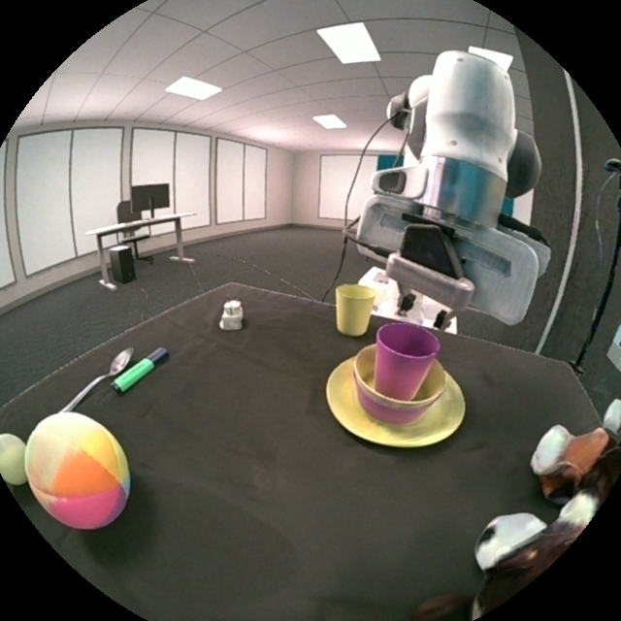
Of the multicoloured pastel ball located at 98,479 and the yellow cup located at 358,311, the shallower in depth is the multicoloured pastel ball.
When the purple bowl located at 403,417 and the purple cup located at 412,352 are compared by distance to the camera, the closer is the purple bowl.
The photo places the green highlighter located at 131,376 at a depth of 11.4 inches.
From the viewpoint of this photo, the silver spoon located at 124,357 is 13.1 inches away.
